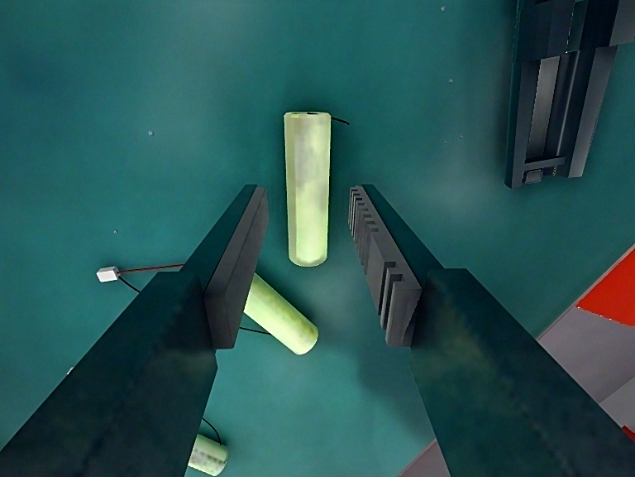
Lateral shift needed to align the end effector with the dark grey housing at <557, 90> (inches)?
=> Right by 3.0 inches.
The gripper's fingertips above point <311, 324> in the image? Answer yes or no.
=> Yes.
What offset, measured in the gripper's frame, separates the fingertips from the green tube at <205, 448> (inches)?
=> Left by 2.4 inches; down by 5.8 inches; forward by 0.3 inches.
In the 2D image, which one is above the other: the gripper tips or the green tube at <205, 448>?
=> The gripper tips.
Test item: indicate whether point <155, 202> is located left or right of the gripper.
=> Left.
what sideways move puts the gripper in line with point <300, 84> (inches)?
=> Left by 0.1 inches.
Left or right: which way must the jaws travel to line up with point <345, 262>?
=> Right.
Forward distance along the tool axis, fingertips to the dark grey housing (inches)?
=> 0.4 inches.
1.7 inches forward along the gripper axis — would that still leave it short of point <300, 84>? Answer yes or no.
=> No.
